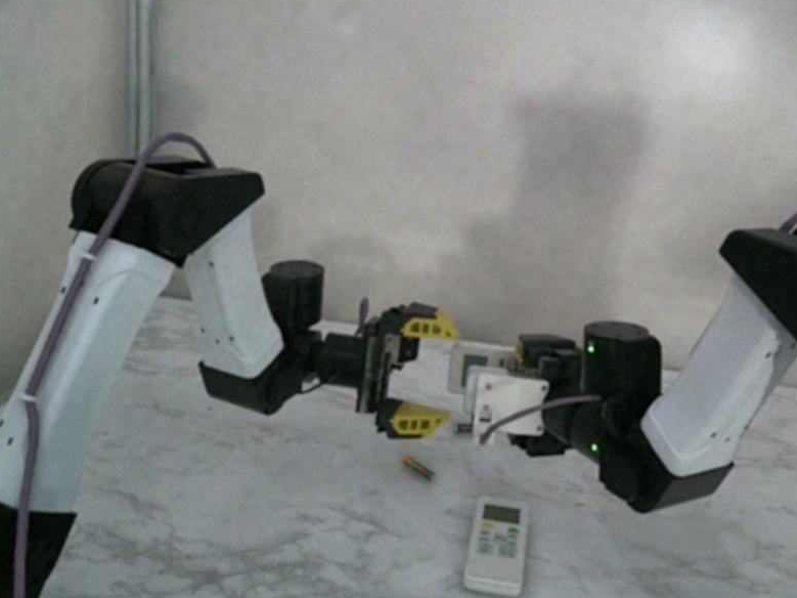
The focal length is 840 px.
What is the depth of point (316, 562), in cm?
79.2
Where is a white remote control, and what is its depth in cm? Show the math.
Position in the image: (496, 560)
Opposite edges: (470, 537), (524, 546)
Apparent size = sqrt((524 - 470)^2 + (546 - 537)^2) = 55 px
Real size ≈ 5.4 cm
Depth = focal length * real size / apparent size = 840 * 5.4 / 55 = 82.5 cm
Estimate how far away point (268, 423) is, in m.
1.021
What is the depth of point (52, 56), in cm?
110.0
